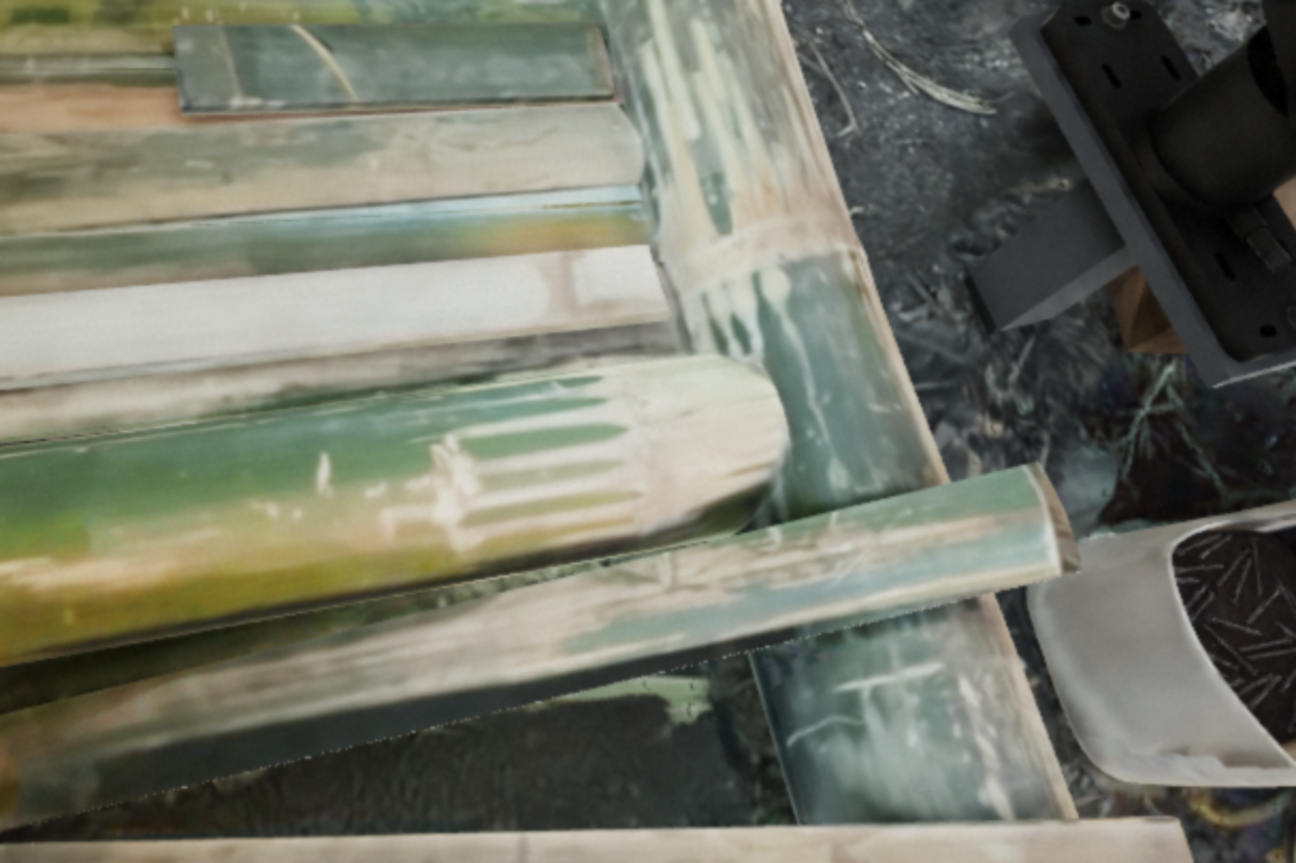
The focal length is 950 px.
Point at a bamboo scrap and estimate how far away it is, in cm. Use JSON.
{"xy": [271, 77], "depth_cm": 45.3}
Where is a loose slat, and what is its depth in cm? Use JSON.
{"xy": [911, 544], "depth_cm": 38.8}
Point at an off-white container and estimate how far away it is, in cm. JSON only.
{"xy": [1137, 674], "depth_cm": 44.3}
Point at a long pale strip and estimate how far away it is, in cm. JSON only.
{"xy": [282, 303], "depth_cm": 41.2}
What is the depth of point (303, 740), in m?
0.392
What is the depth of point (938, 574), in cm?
38.5
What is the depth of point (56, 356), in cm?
38.2
